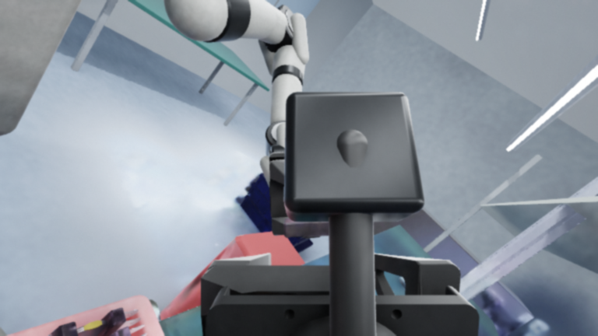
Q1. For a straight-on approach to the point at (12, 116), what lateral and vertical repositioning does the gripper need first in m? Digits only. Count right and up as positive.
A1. (-0.364, +0.119)

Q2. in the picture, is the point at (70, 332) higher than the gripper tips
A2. no

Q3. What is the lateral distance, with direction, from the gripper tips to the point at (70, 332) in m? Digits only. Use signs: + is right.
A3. -0.229

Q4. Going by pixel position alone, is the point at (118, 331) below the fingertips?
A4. yes

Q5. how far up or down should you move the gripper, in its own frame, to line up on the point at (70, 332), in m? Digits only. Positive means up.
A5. -0.087

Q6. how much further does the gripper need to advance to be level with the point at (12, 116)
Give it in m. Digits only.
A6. 0.138

